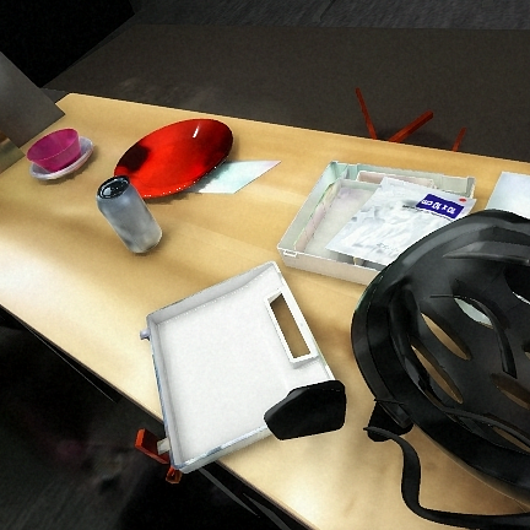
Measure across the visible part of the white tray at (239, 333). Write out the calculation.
Actual size ≈ 20.0 cm
Edges: (159, 397), (308, 328)
Apparent size = √((308 − 159)² + (397 − 328)²) = 164 px
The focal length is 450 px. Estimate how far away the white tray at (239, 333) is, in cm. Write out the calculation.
Distance from the camera = focal length × actual size ÷ apparent size = 450 × 20.0 ÷ 164 = 54.9 cm
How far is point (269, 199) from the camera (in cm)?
78.1
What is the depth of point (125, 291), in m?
0.716
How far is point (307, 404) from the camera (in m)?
0.405
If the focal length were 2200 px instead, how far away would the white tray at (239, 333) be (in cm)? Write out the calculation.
Distance from the camera = focal length × actual size ÷ apparent size = 2200 × 20.0 ÷ 164 = 268.3 cm
